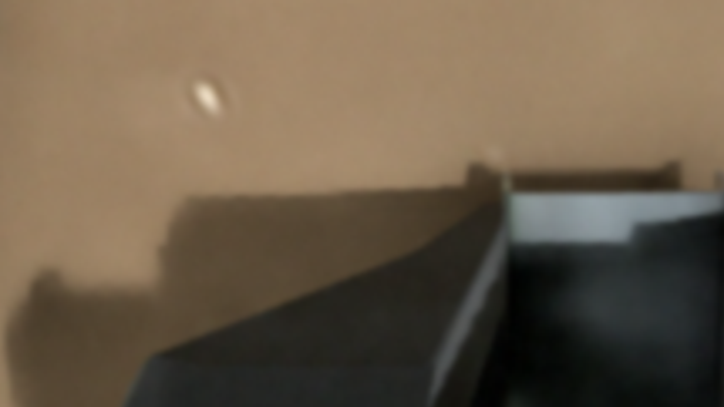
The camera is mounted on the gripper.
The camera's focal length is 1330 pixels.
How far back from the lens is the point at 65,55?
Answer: About 17.8 cm.
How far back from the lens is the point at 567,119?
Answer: About 17.1 cm.
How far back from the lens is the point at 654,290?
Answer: About 14.9 cm.
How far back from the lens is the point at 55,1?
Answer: About 17.6 cm.
